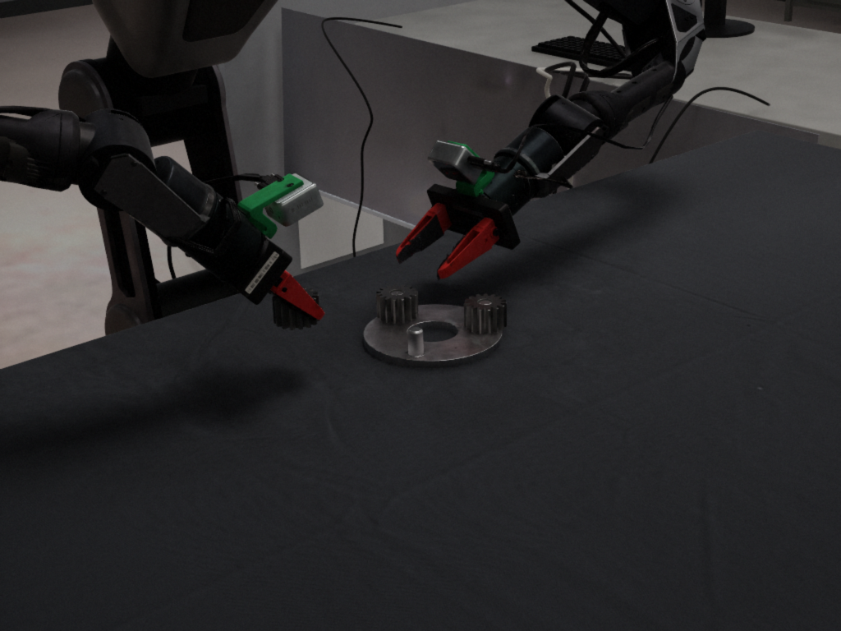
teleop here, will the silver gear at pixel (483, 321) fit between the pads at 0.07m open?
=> Yes.
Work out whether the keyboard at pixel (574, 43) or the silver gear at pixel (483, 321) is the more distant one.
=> keyboard
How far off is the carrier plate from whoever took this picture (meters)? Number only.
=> 1.30
